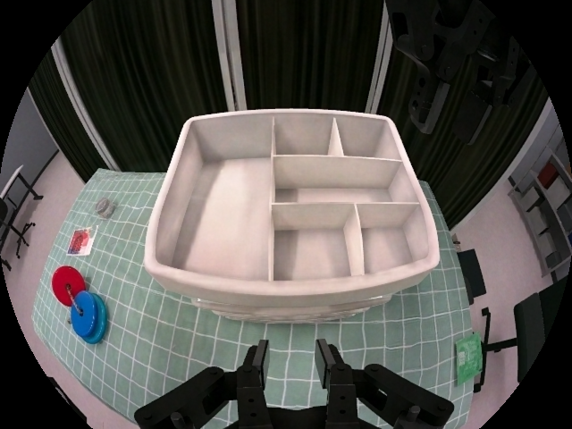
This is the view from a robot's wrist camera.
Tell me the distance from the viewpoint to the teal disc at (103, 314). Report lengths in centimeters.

~24.3 cm

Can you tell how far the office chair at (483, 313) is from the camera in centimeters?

~75.8 cm

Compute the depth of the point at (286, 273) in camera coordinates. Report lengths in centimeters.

~13.7 cm

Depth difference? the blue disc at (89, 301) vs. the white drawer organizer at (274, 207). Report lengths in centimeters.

~10.5 cm

